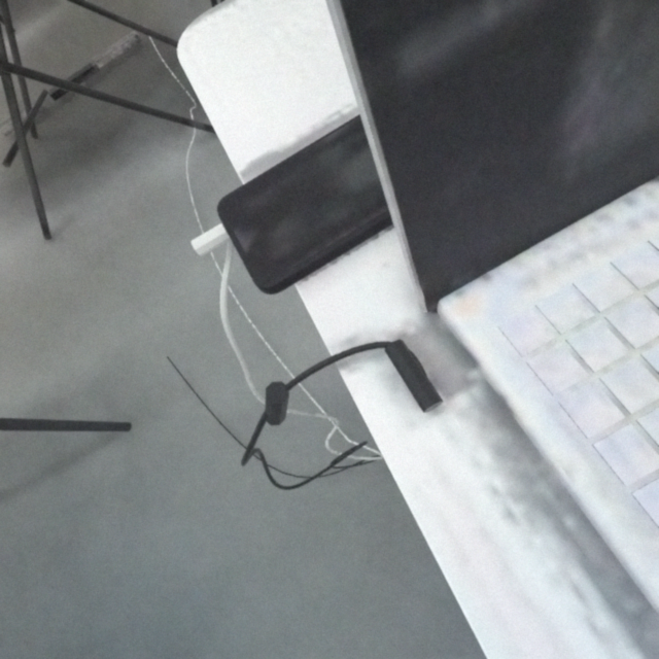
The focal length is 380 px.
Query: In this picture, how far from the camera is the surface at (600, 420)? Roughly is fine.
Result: Roughly 0.14 m.
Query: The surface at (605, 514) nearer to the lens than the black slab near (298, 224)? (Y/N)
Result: Y.
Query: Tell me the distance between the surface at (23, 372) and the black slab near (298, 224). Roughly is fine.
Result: Roughly 1.31 m.
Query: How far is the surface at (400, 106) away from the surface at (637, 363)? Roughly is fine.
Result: Roughly 0.13 m.
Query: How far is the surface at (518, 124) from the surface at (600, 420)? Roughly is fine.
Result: Roughly 0.11 m.
